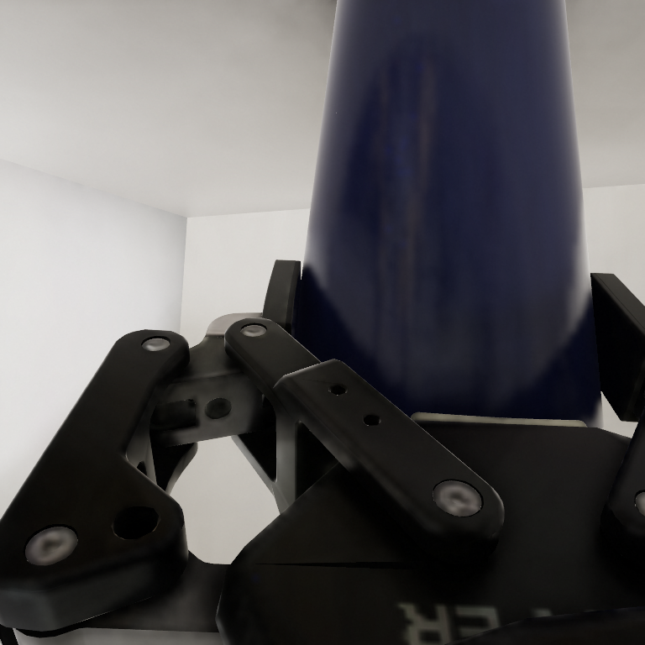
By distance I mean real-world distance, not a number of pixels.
What's the straight distance from point (430, 622) over to point (620, 321)? Answer: 97 mm
In this picture, how far from the camera is point (219, 184)? Answer: 391 mm
Report the point-to-point distance between point (219, 184) and point (275, 475). Answer: 309 mm
which is deeper point (430, 622) or point (422, 85) Answer: point (422, 85)
